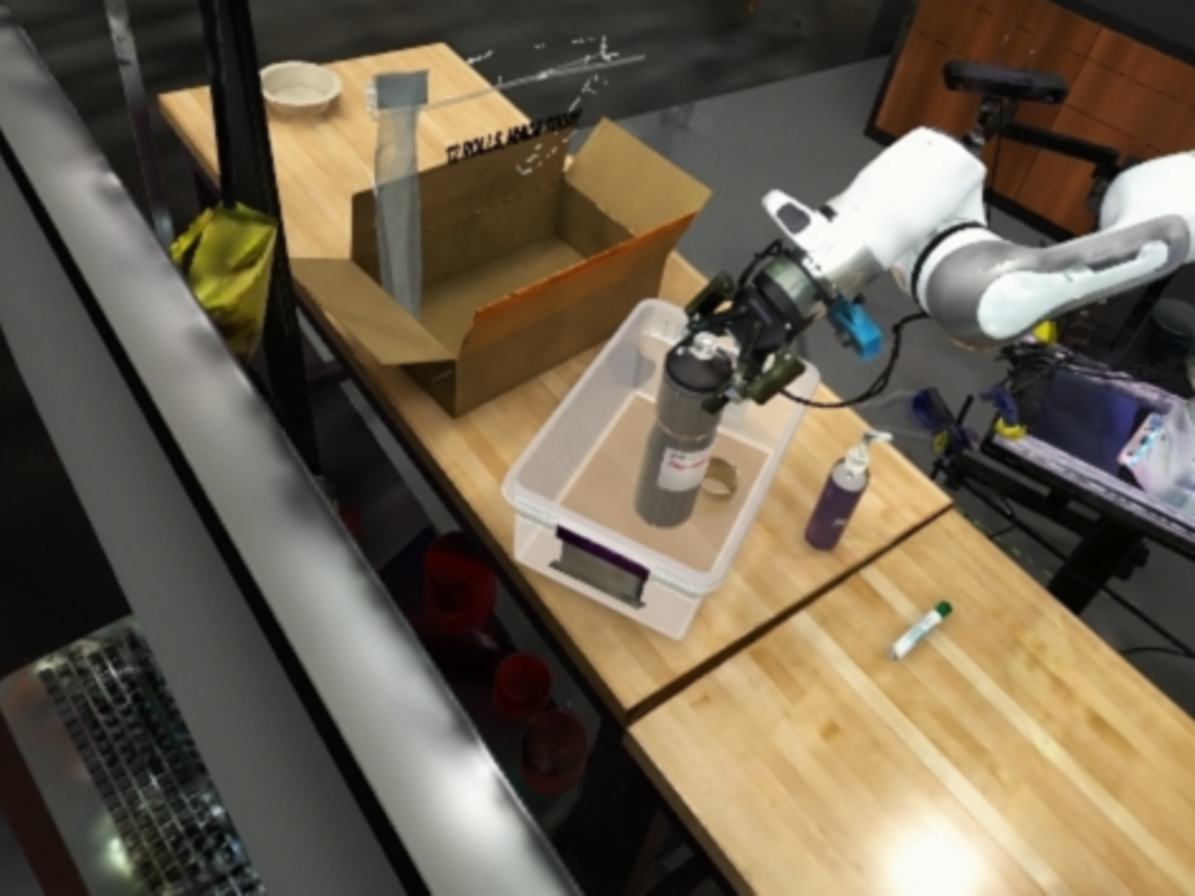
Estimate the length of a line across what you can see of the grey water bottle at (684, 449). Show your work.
Physical span ~ 6.8 cm
Opposite edges: (646, 441), (708, 455)
Span in pixels = sqrt((708 - 646)**2 + (455 - 441)**2) = 64 px
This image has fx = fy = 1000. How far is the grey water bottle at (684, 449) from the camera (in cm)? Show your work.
Distance = focal length * physical span / span in pixels = 1000 * 6.8 / 64 = 106.2 cm
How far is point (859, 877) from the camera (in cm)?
103.5
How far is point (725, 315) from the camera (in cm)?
100.0
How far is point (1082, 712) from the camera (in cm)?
121.5
